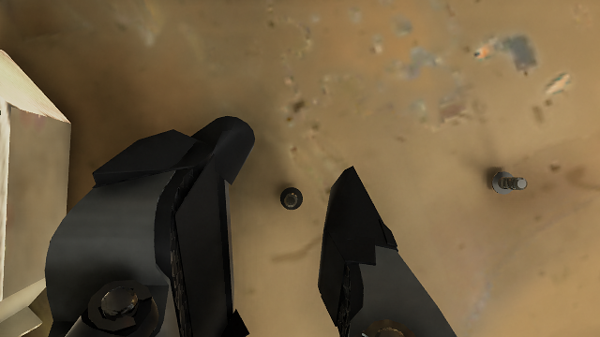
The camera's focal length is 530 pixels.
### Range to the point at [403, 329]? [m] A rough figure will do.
About 0.08 m from the camera.

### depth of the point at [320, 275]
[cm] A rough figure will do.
Around 12 cm.

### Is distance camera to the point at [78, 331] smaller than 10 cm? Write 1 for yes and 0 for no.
1

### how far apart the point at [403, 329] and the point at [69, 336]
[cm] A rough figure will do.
Estimated: 5 cm.

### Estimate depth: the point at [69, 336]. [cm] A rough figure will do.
It's about 7 cm away.

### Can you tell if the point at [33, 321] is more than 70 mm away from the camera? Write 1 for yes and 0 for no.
1

